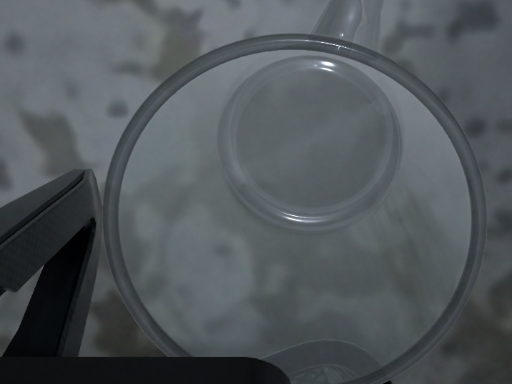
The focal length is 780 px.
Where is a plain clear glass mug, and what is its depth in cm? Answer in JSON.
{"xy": [302, 263], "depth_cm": 20.6}
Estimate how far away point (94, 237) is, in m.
0.167
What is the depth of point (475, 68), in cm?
23.0
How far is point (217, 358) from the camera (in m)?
0.094
